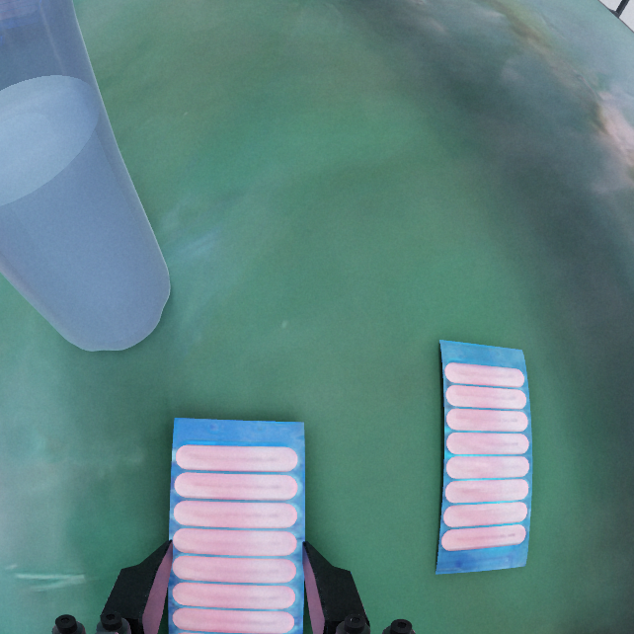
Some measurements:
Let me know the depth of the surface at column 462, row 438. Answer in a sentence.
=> It's 19.8 cm away.
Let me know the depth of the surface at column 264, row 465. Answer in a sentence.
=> It's 16.8 cm away.
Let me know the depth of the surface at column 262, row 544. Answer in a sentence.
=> It's 15.5 cm away.
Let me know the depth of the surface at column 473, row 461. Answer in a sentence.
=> It's 19.4 cm away.
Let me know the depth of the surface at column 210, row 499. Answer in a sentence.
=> It's 15.9 cm away.
